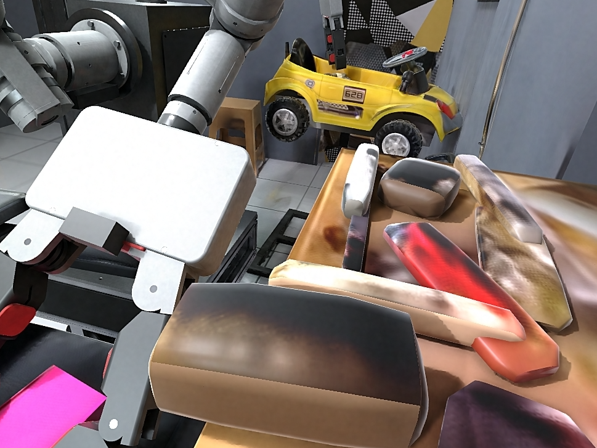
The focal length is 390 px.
Query: I want to know how far the long thin dark bar located at (x=361, y=227) is from the camera. In m, please. Leave out the unit.
Result: 0.33
Query: How far off is the long thin dark bar located at (x=361, y=227) from the black brown block located at (x=307, y=339), in m? Leave out the unit.
Result: 0.18
Query: Does the black brown block located at (x=307, y=339) appear deeper in the image than the flat red bar located at (x=431, y=249)?
Result: No.
Query: Please report the distance between the lens and the yellow toy car located at (x=325, y=102). In m, please. Leave out the unit.
Result: 1.40
Query: Give me the range from the camera to the point at (x=485, y=235). In m, please. Leave out the unit.
Result: 0.32
Query: I'm wondering how far the flat red bar located at (x=431, y=249) is from the yellow toy car located at (x=325, y=102). In m, please. Leave out the unit.
Result: 1.20
Query: What is the distance between the camera and the point at (x=131, y=160), in m? Leave out the unit.
Result: 0.35
Query: Which is closer to where the photo was taken from, the point at (x=42, y=316) or the point at (x=28, y=117)?
Result: point at (x=28, y=117)
